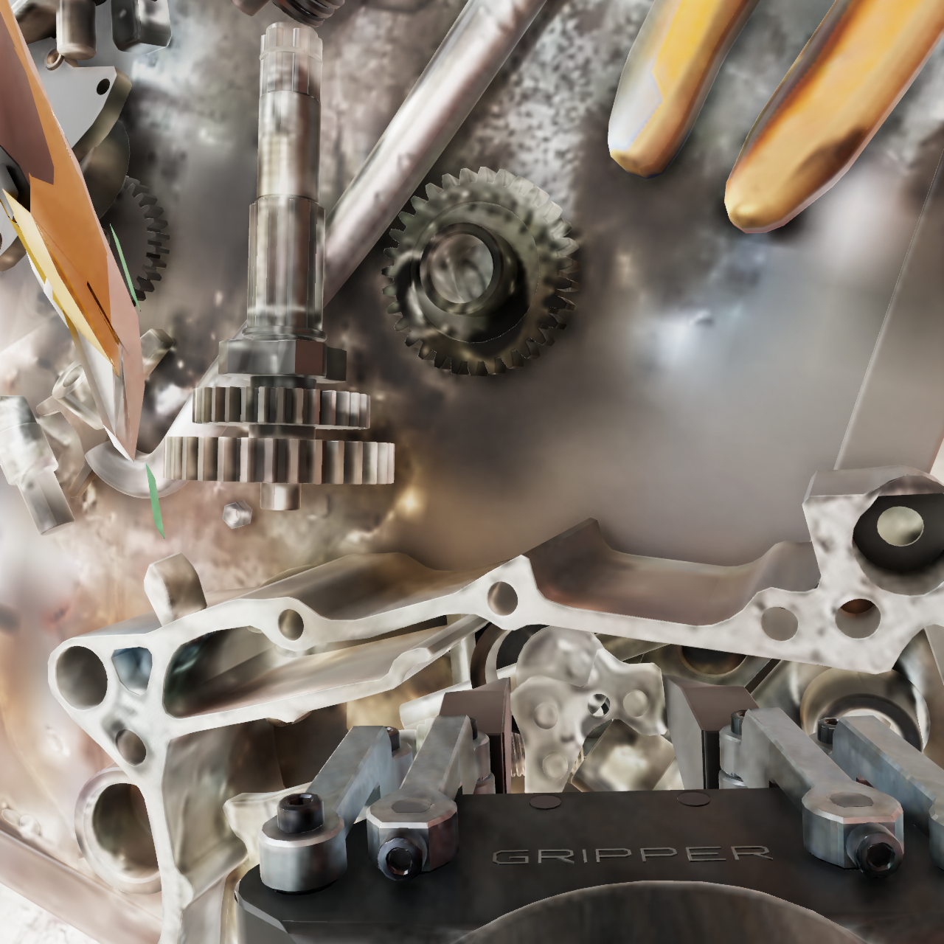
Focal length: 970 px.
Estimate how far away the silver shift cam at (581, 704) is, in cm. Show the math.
Physical span ≈ 3.4 cm
Edge pixels: (513, 716), (663, 690)
Span in the image = √((663 - 513)² + (716 - 690)²) = 152 px
Depth = focal length · physical span / span in the image = 970 · 3.4 / 152 = 21.7 cm
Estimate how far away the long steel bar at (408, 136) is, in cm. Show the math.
Physical span ≈ 1.6 cm
Edge pixels: (389, 123), (438, 157)
Span in the image = √((438 - 389)² + (157 - 123)²) = 60 px
Depth = focal length · physical span / span in the image = 970 · 1.6 / 60 = 25.9 cm
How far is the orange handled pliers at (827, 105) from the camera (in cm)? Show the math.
Physical span ≈ 2.4 cm
Edge pixels: (784, 76), (873, 135)
Span in the image = √((873 - 784)² + (135 - 76)²) = 107 px
Depth = focal length · physical span / span in the image = 970 · 2.4 / 107 = 21.8 cm
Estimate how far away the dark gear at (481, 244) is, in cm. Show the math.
Physical span ≈ 5.6 cm
Edge pixels: (481, 166), (481, 375)
Span in the image = 375 - 166 = 209 px
Depth = focal length · physical span / span in the image = 970 · 5.6 / 209 = 26.0 cm
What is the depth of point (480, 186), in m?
0.261
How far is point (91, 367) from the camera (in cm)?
11.1
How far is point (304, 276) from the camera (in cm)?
25.9
